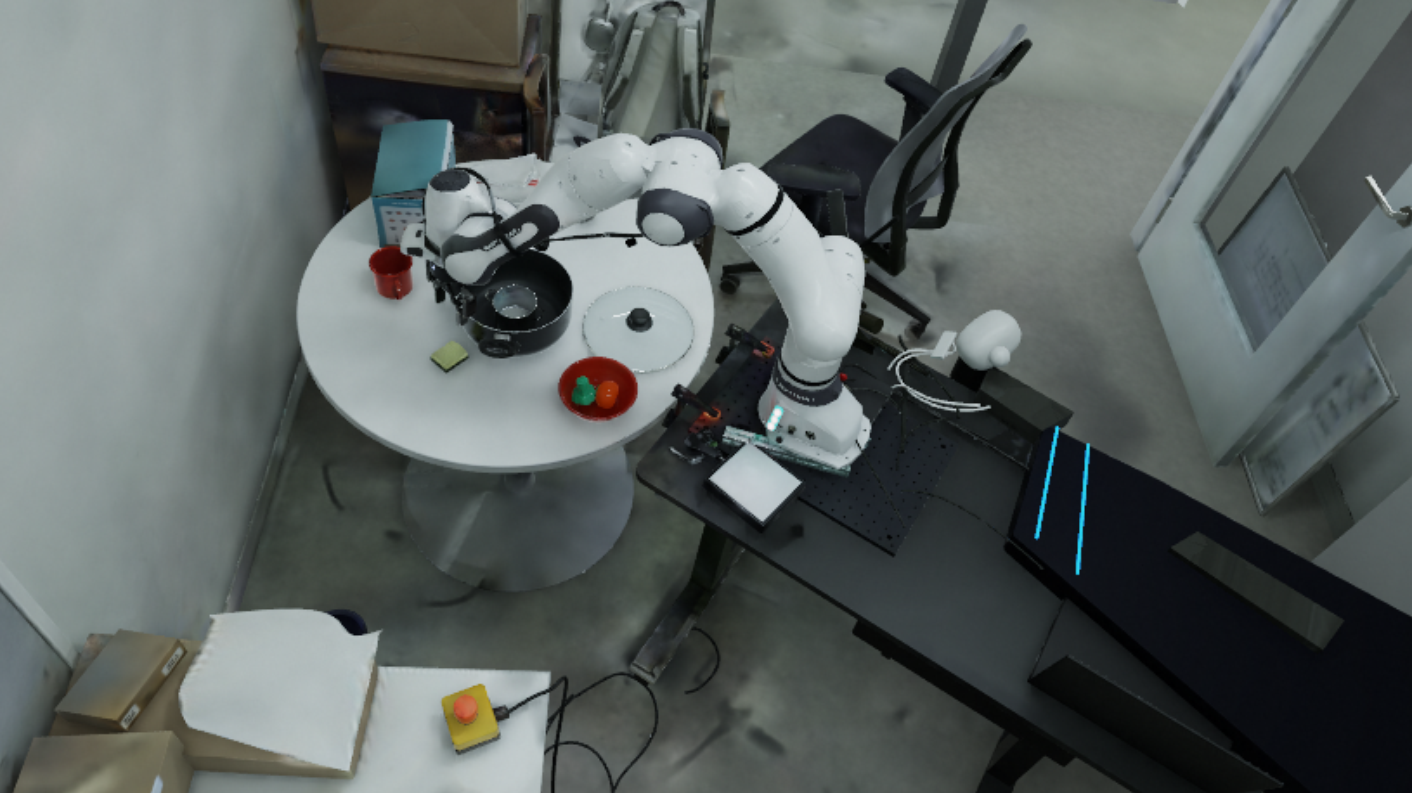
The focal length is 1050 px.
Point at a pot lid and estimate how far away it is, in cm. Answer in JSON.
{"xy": [666, 328], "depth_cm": 230.6}
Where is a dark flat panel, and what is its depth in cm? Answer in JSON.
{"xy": [1194, 747], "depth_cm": 159.4}
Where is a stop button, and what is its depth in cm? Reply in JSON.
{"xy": [466, 731], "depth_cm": 168.3}
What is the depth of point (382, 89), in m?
2.805
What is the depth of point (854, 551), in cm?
193.7
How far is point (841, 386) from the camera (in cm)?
194.6
